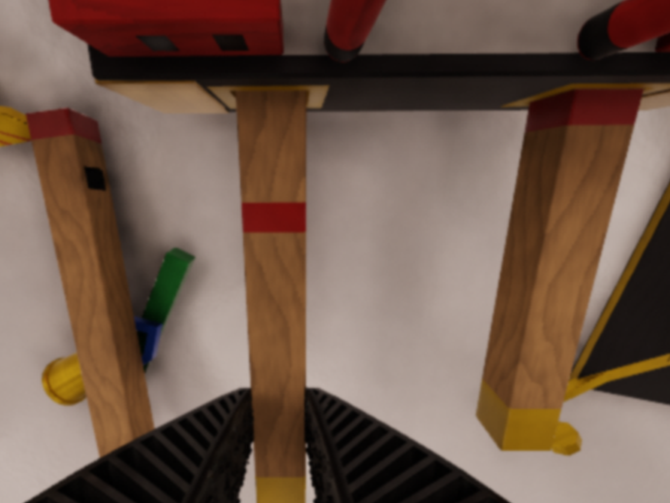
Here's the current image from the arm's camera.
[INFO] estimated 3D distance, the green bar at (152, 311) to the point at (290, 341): 93 mm
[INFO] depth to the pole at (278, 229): 67 mm
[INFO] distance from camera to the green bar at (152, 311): 134 mm
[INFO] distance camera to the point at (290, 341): 73 mm
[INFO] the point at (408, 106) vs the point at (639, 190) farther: the point at (639, 190)
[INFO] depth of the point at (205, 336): 147 mm
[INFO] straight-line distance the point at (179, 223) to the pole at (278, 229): 87 mm
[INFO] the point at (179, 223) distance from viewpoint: 135 mm
